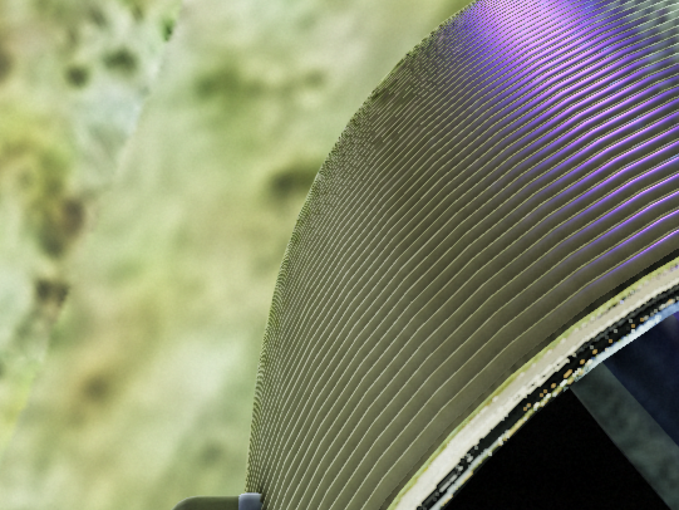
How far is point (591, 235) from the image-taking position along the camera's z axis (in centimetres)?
6.3

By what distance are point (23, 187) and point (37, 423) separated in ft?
0.11

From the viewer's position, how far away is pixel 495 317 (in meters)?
0.06

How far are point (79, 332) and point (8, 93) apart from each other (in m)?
0.03

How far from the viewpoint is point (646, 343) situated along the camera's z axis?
4.82 inches

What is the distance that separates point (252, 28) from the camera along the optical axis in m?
0.18

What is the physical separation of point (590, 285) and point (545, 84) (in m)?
0.03

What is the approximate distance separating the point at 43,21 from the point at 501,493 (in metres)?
0.08

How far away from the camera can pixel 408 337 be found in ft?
0.23

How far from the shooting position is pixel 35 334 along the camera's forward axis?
0.19 metres

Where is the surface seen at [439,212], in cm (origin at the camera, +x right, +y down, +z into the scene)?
(0.6, -0.2, 7.9)

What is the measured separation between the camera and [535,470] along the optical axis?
175mm

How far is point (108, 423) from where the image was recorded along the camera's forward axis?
0.631ft

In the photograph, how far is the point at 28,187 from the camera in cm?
18.2

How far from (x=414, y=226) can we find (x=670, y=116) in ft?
0.06

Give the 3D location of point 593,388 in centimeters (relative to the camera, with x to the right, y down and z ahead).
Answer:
(2.2, 1.2, 12.3)

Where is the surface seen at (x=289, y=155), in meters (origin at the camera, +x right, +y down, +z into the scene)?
(-0.007, -0.013, 0.181)
